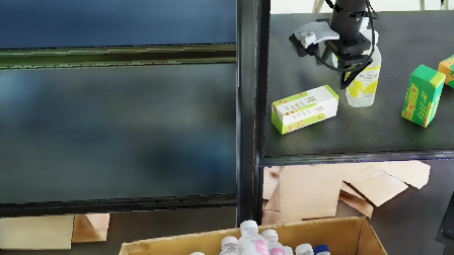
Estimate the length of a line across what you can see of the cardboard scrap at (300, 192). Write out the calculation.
Actual size ≈ 16.4 cm
Edges: (279, 193), (339, 191)
Apparent size = √((339 - 279)² + (193 - 191)²) = 60 px
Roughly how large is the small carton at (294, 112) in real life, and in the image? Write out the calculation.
Actual size ≈ 13.9 cm
Edges: (271, 120), (338, 98)
Apparent size = √((338 - 271)² + (120 - 98)²) = 71 px
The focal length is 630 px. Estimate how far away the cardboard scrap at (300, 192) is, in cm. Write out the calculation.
Depth = focal length · actual size / apparent size = 630 · 16.4 / 60 = 172.2 cm
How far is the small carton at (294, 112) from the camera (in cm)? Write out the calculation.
Depth = focal length · actual size / apparent size = 630 · 13.9 / 71 = 123.3 cm
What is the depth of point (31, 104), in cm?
143.3
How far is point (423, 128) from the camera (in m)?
1.254
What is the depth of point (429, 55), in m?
1.440
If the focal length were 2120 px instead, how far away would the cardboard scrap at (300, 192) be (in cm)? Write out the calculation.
Depth = focal length · actual size / apparent size = 2120 · 16.4 / 60 = 579.5 cm
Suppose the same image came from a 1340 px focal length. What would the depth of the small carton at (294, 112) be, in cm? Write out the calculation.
Depth = focal length · actual size / apparent size = 1340 · 13.9 / 71 = 262.3 cm
